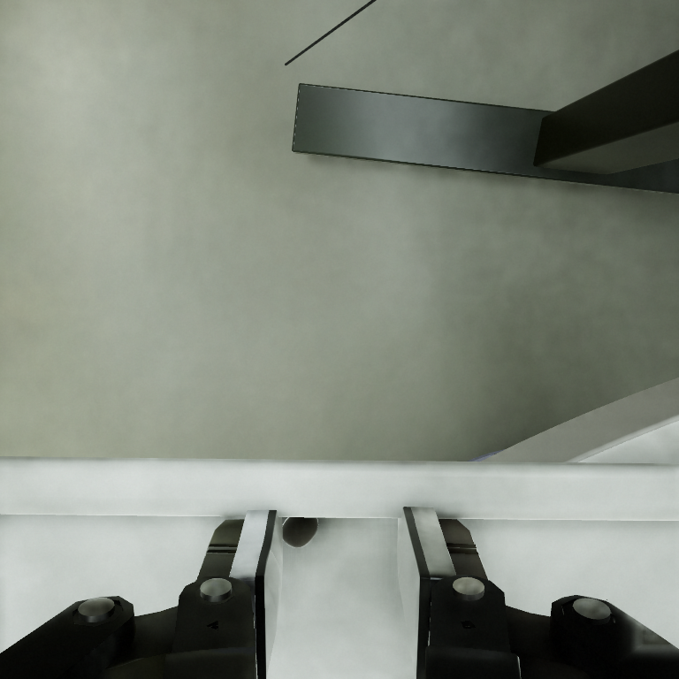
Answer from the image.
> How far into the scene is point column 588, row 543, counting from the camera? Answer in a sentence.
In this image, the depth of point column 588, row 543 is roughly 18.8 cm.
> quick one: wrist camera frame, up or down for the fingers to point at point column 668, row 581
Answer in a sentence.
To point straight at point column 668, row 581, the robot's hand shifts in its camera picture down.
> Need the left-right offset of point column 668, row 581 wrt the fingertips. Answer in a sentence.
The sideways correction needed to align the end effector with point column 668, row 581 is 8.3 cm right.
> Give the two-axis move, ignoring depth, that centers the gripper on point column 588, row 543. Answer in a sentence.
The sideways and vertical offset from the gripper's axis to point column 588, row 543 is 6.2 cm right and 0.9 cm down.
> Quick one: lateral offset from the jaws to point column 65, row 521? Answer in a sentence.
Relative to the jaws, the side-to-side position of point column 65, row 521 is 6.8 cm left.
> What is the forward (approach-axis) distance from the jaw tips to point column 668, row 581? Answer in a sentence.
The axial distance from the jaws to point column 668, row 581 is 1.6 cm.
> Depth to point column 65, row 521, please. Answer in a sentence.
Measured from the camera, point column 65, row 521 is 18.5 cm away.
